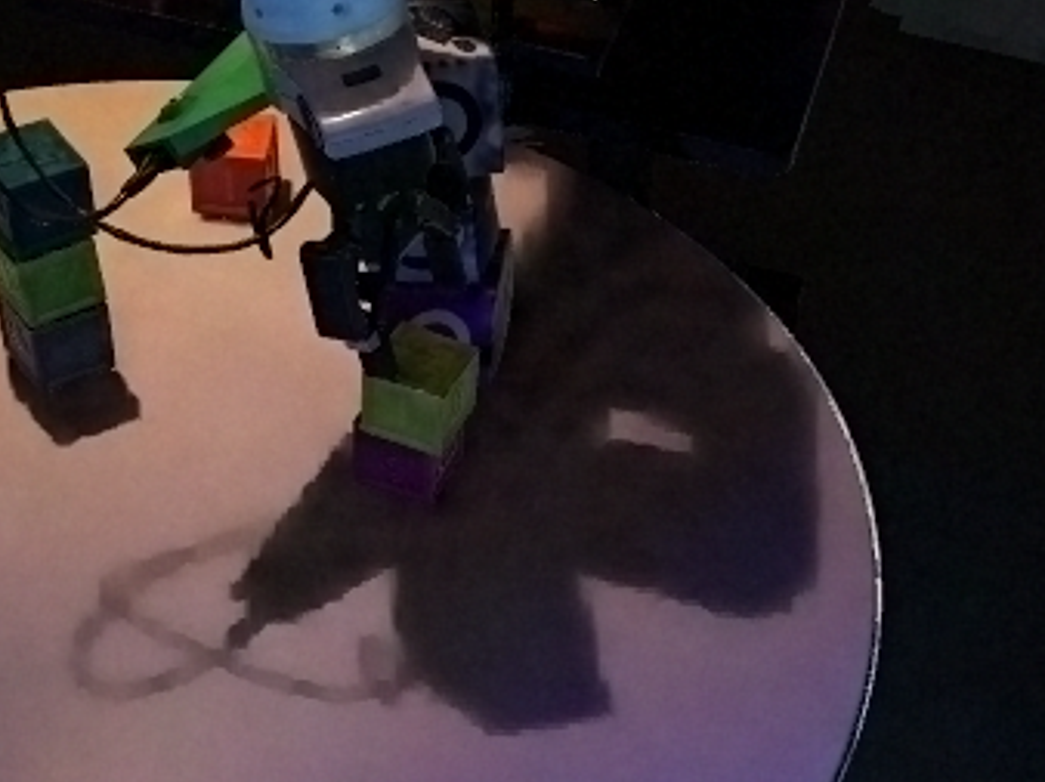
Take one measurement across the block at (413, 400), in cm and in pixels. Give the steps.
Physical size ≈ 7.2 cm
Endpoints: (399, 445), (436, 334)
Apparent size = √((436 − 399)² + (445 − 334)²) = 117 px
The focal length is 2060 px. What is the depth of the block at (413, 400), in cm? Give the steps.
Depth = focal length × physical size / apparent size = 2060 × 7.2 / 117 = 126.8 cm
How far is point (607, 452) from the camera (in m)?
1.379
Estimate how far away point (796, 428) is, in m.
1.420
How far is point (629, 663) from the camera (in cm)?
125.9
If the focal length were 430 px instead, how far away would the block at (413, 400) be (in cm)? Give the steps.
Depth = focal length × physical size / apparent size = 430 × 7.2 / 117 = 26.5 cm
